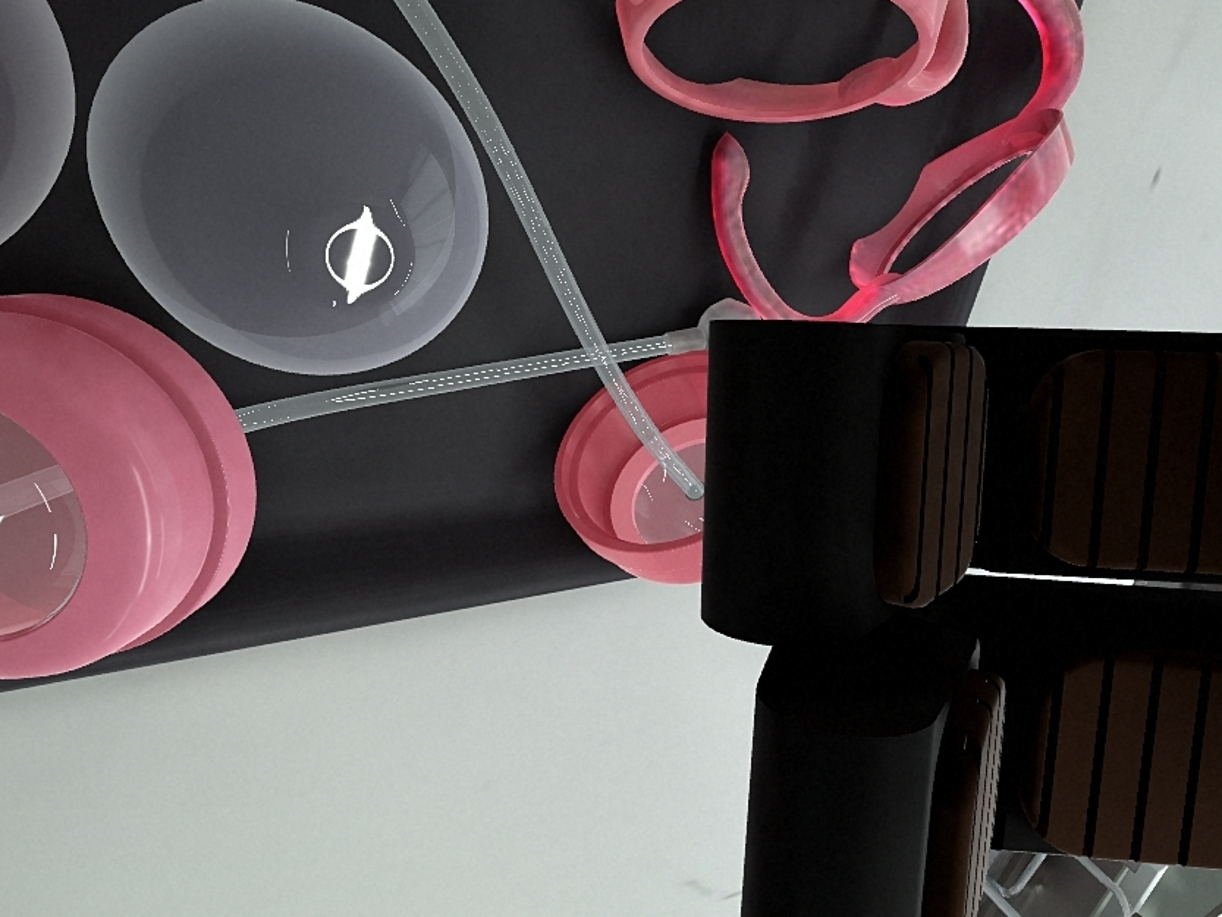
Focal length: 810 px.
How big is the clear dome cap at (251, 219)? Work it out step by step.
Physical span ~ 5.3 cm
Opposite edges: (163, 308), (409, 61)
Span in pixels = sqrt((409 - 163)**2 + (308 - 61)**2) = 349 px
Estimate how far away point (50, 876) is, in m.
0.19
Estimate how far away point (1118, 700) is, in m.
0.07
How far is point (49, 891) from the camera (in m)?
0.19
